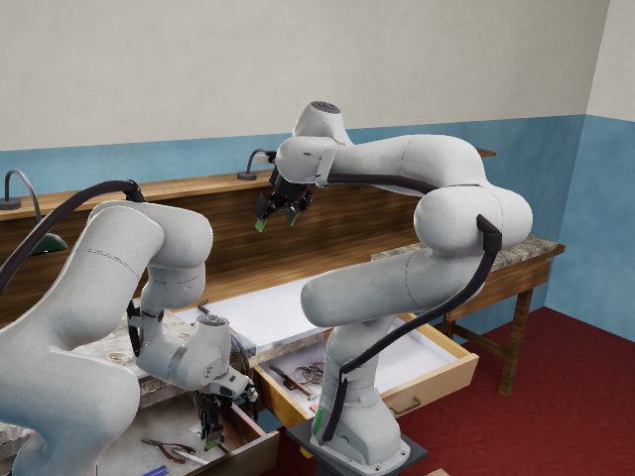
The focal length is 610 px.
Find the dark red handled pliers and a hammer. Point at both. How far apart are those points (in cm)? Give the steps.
Dark red handled pliers: pixel (182, 461), depth ≈ 151.0 cm
Hammer: pixel (310, 395), depth ≈ 175.1 cm
Gap in the image plane ≈ 33.0 cm
Depth gap = 175.1 - 151.0 = 24.1 cm
Straight-line distance = √(gap in the image plane² + depth gap²) = √(33.0² + 24.1²) = 40.9 cm
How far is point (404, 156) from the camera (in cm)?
105.1
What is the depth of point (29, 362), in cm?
80.9
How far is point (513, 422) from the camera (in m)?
3.02
